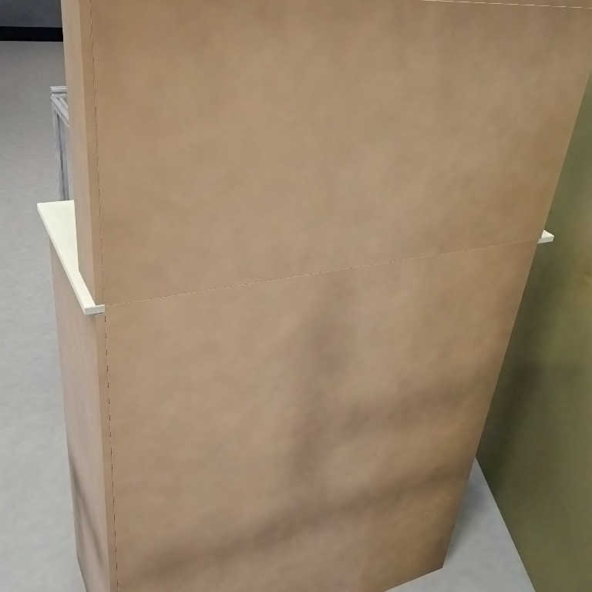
(1) I'm checking: the spot at pixel (92,391) further than 10 inches from the camera? (yes/no)
Solution: Yes
(2) Between the spot at pixel (210,2) and the spot at pixel (365,533), which is further from where the shot was taken?
Solution: The spot at pixel (365,533)
(3) How do the spot at pixel (343,466) and the spot at pixel (176,346) compare, which is closer to the camera?
Solution: The spot at pixel (176,346)
(4) What depth does the camera see the spot at pixel (183,20) at? (Unit: inches)
Solution: Approx. 23.7 inches
(5) How far is the spot at pixel (142,449) from me, looking through this camera? (Unit: inches)
Solution: Approx. 32.1 inches
(6) Please compute the straight-line distance between the spot at pixel (142,449) and the spot at pixel (343,466). (Unit: inches)
Solution: Approx. 12.7 inches
